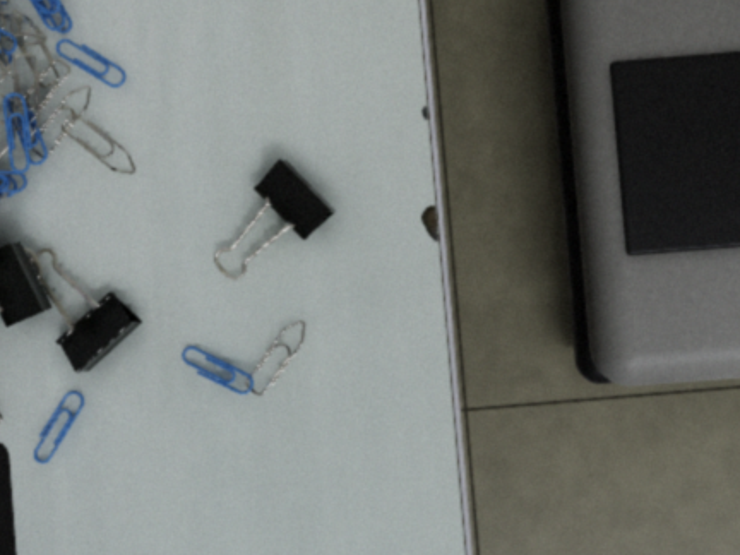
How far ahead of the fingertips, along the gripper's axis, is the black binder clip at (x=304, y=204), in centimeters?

about 20.3 cm

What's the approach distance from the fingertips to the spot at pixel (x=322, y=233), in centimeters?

about 20.9 cm

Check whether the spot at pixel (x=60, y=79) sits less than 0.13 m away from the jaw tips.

no

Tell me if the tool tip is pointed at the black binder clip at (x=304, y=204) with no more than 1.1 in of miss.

no

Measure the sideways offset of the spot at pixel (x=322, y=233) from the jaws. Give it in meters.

left: 0.044 m

